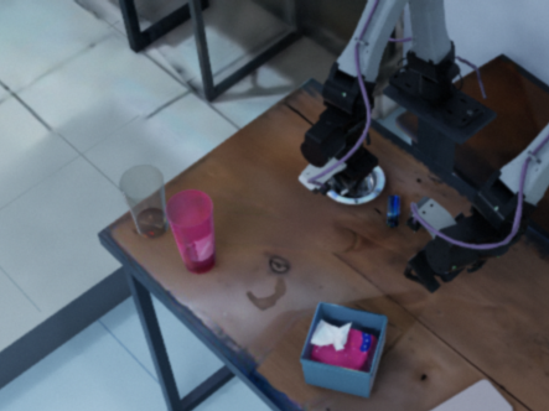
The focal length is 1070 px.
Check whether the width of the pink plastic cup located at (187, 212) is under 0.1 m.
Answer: yes
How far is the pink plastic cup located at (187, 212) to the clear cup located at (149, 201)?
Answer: roughly 0.07 m
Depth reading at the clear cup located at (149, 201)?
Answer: roughly 1.98 m
